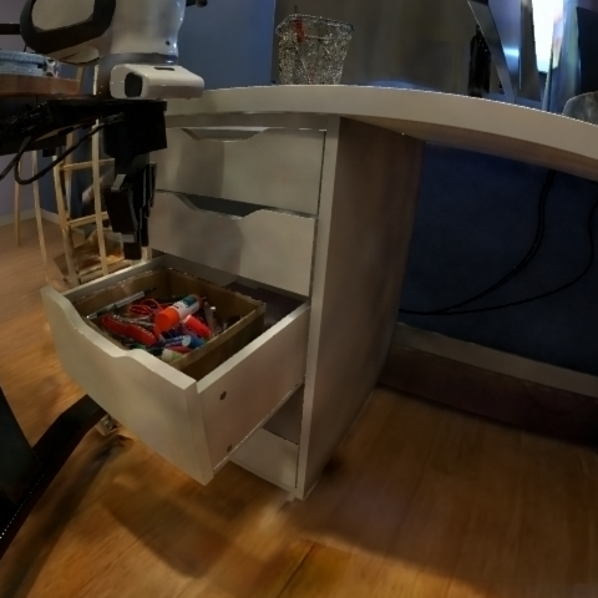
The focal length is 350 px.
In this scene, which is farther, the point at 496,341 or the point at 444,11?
the point at 496,341

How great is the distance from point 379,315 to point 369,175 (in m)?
0.383

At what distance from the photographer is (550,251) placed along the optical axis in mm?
867

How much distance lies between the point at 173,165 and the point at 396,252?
0.519m

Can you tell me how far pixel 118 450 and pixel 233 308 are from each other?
517 mm

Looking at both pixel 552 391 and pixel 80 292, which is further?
pixel 552 391

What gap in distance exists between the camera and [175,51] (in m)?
0.278

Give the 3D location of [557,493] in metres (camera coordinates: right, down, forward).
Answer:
(0.620, 0.497, 0.604)

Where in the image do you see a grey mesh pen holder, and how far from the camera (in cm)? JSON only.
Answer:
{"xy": [283, 79], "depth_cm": 43.3}

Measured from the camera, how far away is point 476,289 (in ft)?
3.393

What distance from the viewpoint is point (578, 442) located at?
0.739 metres

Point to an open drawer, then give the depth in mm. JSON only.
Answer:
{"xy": [243, 394], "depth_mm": 372}

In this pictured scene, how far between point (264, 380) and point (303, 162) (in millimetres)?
261

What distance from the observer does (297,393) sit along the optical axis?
53.2 cm

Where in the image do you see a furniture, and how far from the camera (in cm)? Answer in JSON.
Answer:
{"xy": [94, 158], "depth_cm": 81.9}

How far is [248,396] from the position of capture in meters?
0.383

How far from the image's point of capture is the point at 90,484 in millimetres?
612

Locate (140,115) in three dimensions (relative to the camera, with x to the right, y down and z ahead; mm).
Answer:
(-160, -177, 289)

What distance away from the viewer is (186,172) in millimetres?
489

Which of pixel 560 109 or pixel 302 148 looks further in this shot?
pixel 560 109
